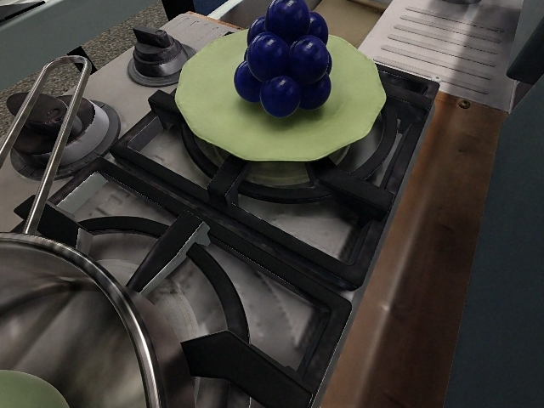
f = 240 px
- how far away is the point at <101, 260> from the camera in this shot
- 103 millimetres.
- How far from the camera would you say the blue fruit at <275, 68> is?
- 92 millimetres.
- Which one is less deep in the scene, the knob at <162, 53> or the point at <303, 246>?
- The point at <303, 246>.
- Find the distance between the point at <354, 365> and the camera.
- 96 millimetres.
- Pick the farther one: the point at <329, 144> or the point at <468, 84>.
- The point at <468, 84>.
- Depth of the point at <400, 316> from the viewer?
- 104 millimetres.
- Please tell me the depth of the point at <253, 317> as seen from the camera.
- 93 millimetres.
